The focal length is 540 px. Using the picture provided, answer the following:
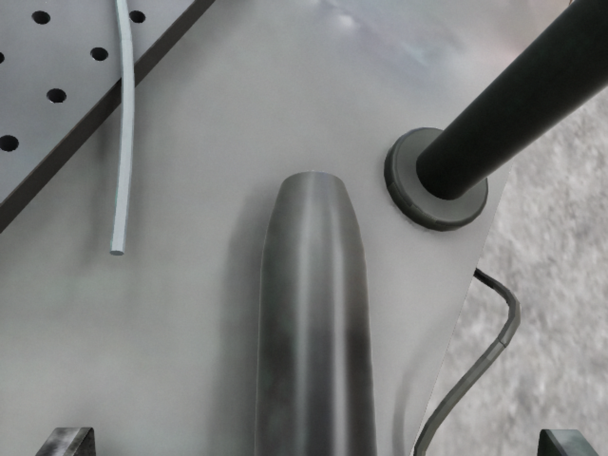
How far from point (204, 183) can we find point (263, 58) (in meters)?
0.074

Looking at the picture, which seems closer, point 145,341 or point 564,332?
point 145,341

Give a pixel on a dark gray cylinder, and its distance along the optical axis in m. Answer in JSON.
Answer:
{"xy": [295, 383], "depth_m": 0.164}

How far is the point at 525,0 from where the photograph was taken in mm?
340

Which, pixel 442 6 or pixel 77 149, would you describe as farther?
pixel 442 6

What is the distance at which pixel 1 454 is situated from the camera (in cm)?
16.4

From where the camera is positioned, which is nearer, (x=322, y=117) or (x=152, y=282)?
(x=152, y=282)

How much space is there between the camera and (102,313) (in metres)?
0.188

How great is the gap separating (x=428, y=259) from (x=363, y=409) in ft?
0.306

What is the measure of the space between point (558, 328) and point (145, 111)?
4.117 ft

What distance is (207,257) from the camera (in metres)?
0.208

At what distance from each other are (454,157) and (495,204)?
5.9 cm

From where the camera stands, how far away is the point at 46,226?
0.636 feet

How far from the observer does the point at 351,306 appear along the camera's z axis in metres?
0.177

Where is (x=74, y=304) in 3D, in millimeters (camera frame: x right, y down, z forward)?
(-79, 26, 187)

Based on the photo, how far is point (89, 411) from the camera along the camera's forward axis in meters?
0.176

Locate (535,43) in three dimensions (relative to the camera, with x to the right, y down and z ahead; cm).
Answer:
(7.5, -6.0, 17.7)

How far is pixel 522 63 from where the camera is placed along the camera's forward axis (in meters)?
0.181
